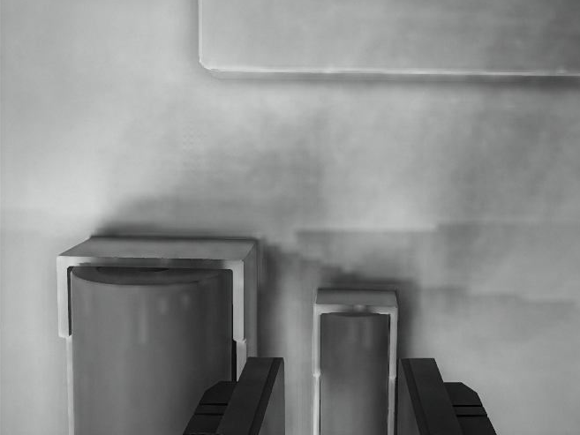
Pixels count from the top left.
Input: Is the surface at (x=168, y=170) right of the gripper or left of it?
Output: Left
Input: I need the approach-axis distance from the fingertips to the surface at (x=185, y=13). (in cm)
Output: Approximately 3.4 cm
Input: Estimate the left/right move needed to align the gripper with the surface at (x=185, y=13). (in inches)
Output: 1.4 in to the left
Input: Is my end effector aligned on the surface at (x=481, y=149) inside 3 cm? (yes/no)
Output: No
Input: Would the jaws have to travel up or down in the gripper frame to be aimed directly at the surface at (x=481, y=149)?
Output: Up
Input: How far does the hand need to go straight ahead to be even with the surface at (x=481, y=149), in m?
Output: Approximately 0.033 m
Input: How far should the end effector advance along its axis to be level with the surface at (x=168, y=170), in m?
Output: Approximately 0.034 m
